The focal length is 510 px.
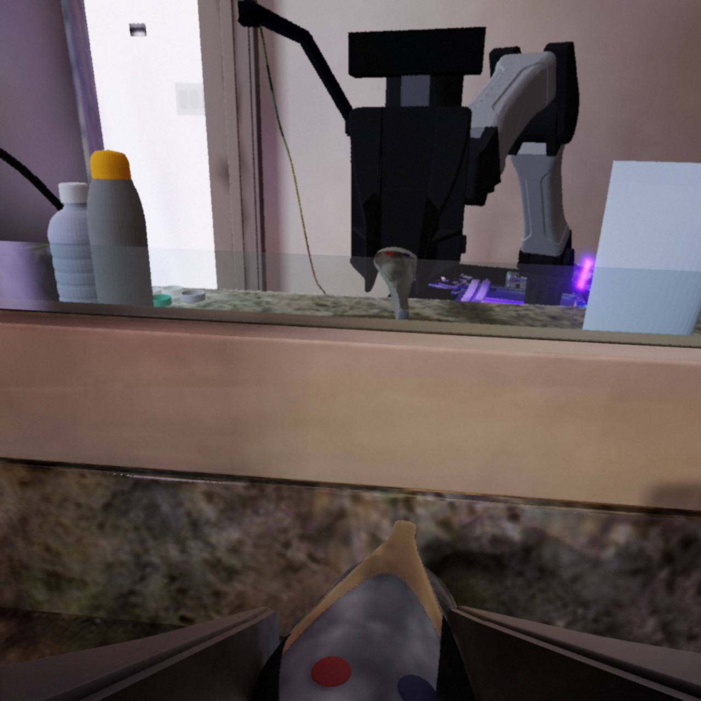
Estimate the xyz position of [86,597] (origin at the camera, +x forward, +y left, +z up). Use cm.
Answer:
(22.7, 11.6, -10.9)

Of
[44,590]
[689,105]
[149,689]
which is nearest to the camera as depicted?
[149,689]

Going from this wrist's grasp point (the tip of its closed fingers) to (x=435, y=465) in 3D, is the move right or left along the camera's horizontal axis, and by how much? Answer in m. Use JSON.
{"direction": "right", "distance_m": 0.030}

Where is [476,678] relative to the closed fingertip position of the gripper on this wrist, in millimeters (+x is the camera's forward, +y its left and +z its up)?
(-19, -14, 5)

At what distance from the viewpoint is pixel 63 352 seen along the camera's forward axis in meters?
0.181

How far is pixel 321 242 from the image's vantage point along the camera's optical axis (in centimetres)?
17.4

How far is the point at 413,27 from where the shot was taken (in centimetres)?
14.9

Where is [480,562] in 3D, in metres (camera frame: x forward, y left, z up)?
(0.199, -0.050, -0.082)

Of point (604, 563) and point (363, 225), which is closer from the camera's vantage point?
point (363, 225)

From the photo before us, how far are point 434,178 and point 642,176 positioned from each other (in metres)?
0.063

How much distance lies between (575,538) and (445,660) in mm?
148

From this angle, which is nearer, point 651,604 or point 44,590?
point 651,604

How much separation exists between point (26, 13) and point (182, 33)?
0.161 ft

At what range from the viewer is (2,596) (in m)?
0.231

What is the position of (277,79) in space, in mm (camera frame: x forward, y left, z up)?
(157, 22, 83)

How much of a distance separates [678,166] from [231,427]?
0.548 ft

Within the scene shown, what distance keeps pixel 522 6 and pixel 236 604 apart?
239mm

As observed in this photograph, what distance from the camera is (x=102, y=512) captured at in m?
0.208

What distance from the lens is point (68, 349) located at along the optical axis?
18.0 centimetres

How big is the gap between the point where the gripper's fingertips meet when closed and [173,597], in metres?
0.173

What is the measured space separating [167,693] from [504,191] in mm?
159

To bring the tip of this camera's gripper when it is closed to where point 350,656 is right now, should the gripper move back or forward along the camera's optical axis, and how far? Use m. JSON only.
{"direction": "back", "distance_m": 0.018}

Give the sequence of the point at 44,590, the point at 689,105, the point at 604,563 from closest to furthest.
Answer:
the point at 689,105 < the point at 604,563 < the point at 44,590

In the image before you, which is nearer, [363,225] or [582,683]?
[582,683]

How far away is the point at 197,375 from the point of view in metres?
0.179

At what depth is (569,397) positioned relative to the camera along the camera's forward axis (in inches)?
6.67

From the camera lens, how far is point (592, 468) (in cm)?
17.8
